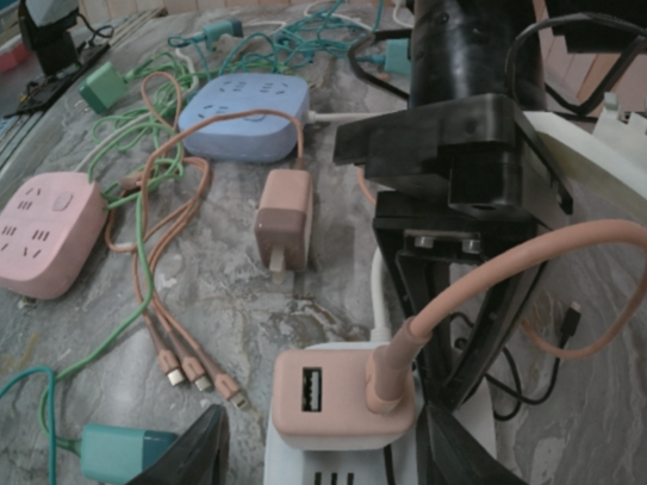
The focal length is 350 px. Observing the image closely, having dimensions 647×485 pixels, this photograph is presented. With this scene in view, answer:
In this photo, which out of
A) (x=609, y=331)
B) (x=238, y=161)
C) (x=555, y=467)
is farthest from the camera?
(x=238, y=161)

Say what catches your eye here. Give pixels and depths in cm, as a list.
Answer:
- orange charging cable [205, 169]: 24.9 cm
- green plug [109, 79]: 29.6 cm
- green charging cable [145, 261]: 17.0 cm
- pink power strip [50, 224]: 18.9 cm
- red box [17, 57]: 49.4 cm
- salmon pink plug [331, 395]: 8.9 cm

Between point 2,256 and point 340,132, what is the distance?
242 millimetres

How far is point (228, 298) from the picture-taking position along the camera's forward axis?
0.195 meters

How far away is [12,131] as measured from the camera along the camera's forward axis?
32.7cm

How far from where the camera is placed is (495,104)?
74 mm

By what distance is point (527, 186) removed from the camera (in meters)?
0.077

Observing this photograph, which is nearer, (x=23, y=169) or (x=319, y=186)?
(x=319, y=186)

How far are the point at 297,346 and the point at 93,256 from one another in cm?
15.7

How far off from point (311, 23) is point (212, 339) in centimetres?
48.2

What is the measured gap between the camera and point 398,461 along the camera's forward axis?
0.119m

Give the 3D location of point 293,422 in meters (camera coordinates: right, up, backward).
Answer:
(-0.008, -0.047, -0.084)

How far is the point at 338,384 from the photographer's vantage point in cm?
9.1

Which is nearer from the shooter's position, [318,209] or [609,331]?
[609,331]

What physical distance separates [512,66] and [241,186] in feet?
0.653

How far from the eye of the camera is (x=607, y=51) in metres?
0.097

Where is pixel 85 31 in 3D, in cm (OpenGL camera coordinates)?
(-53.3, 47.9, -56.1)

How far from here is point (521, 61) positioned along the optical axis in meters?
0.100
